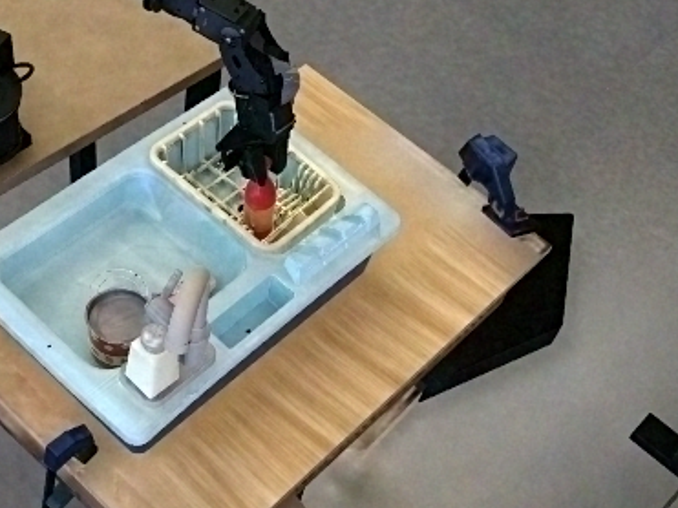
Say the depth of the blue clamp @ <492, 156>.
A. 130.1 centimetres B. 88.9 centimetres
A
So how far away from us is the point at <53, 459> in this picture?
A. 102.5 centimetres B. 302.8 centimetres C. 520.4 centimetres D. 176.2 centimetres
A
If I'm looking through this camera, how far away is the light blue toy sink @ <30, 260>?
A. 56.8 centimetres B. 231.8 centimetres C. 114.7 centimetres
C
How far is the point at <189, 236> from me, looking through this camera?
A. 381.1 centimetres B. 176.4 centimetres C. 120.0 centimetres D. 259.3 centimetres
C
How far does the gray faucet spout @ <198, 280> lie from the point of view of this shot?
A. 91.9 centimetres B. 33.3 centimetres C. 152.8 centimetres D. 55.3 centimetres
A
What's the distance from my viewpoint to the yellow dish rack @ <306, 218>?
A. 118.0 centimetres B. 204.3 centimetres
A
What distance separates the point at <35, 232> from the camera?
A. 112.3 centimetres B. 52.3 centimetres C. 24.4 centimetres
A
